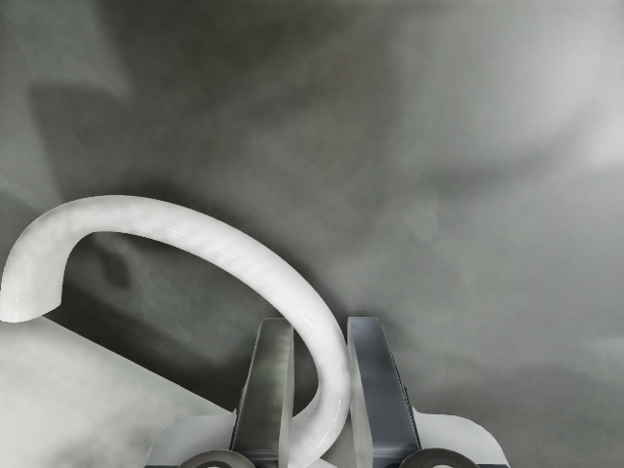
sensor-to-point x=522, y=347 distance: 9.8 cm
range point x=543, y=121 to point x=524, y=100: 0.5 cm
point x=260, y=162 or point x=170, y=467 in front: point x=170, y=467
